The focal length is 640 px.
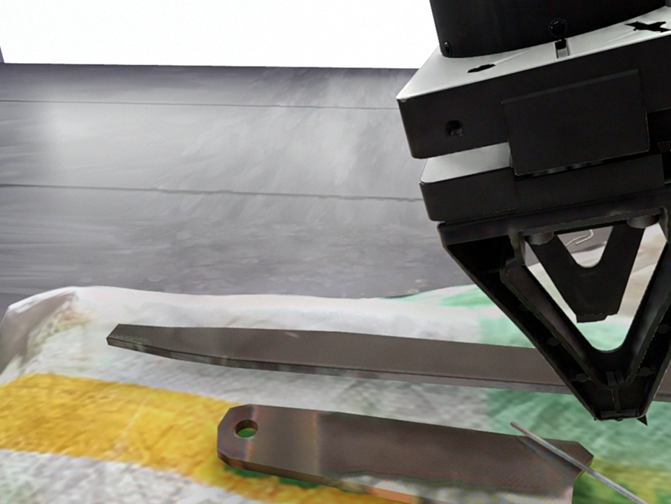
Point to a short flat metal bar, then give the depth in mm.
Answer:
(349, 452), 237 mm

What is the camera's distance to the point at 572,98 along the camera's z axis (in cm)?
11.4

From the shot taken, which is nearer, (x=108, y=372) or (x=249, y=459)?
(x=249, y=459)

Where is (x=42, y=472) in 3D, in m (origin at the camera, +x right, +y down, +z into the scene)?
(-0.109, 0.082, 0.241)

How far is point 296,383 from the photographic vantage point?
0.914 feet

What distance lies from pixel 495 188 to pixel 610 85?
0.03 m

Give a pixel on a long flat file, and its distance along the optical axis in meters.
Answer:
(339,355), 0.280 meters

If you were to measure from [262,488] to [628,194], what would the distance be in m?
0.17

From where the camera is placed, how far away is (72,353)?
307 mm

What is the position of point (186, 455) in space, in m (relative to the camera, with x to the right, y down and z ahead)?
(-0.057, 0.077, 0.245)

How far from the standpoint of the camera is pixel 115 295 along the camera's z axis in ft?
1.11

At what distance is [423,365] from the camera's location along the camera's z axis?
27.4 centimetres

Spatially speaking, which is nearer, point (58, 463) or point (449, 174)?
point (449, 174)

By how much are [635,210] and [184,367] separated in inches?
8.60

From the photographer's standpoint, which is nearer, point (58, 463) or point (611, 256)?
point (611, 256)

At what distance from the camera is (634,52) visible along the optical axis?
0.355ft

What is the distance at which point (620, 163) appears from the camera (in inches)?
4.86

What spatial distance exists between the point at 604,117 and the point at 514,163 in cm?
1.7

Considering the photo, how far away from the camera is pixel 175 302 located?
0.33 m
